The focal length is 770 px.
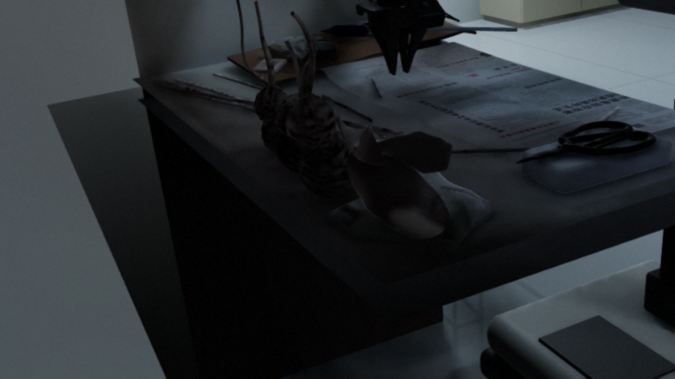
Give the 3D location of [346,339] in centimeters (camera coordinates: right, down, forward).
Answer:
(2.2, 35.0, 180.0)

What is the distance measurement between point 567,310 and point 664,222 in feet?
2.62

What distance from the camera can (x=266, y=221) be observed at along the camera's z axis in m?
1.61

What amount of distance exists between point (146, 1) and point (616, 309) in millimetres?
1081

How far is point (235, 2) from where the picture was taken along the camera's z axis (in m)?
1.43

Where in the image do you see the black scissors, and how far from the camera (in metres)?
(594, 138), 0.839 metres

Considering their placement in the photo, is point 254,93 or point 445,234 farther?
point 254,93

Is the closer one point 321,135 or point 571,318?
point 321,135

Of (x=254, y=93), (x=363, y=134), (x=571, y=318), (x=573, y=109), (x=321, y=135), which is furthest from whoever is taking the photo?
(x=571, y=318)

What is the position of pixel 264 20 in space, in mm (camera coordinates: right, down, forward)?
(-139, -321, 1462)

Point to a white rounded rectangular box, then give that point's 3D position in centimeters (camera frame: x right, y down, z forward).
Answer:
(575,173), at (24.1, -1.7, 78.3)

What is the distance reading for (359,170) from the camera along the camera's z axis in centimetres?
67.1

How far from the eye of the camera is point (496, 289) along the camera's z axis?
6.635 feet

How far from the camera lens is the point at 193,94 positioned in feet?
4.10

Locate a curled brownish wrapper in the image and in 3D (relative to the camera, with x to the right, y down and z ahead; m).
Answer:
(383, 185), at (0.040, -0.003, 0.665)

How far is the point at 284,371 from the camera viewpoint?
1.75 m

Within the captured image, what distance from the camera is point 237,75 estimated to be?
136.1 cm

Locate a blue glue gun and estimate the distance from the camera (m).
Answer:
(350,28), 1.431 m

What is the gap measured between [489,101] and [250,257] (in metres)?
0.71

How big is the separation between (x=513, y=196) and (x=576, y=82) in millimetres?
411

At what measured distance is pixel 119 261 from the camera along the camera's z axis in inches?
92.96

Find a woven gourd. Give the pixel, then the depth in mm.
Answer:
[316,132], 774 mm
